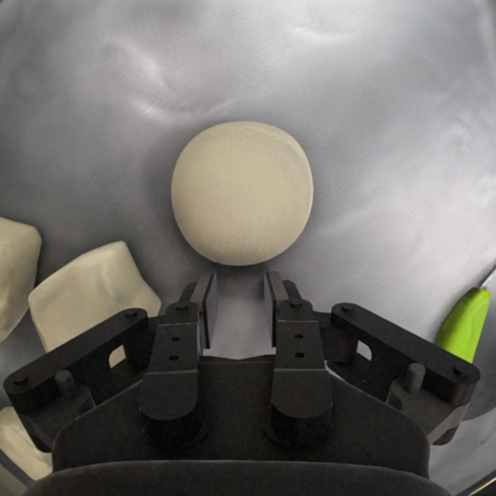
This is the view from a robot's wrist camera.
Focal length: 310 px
Q: How far would the fingers have to move in a straight line to touch the spot at 369,48?
A: 14.3 centimeters
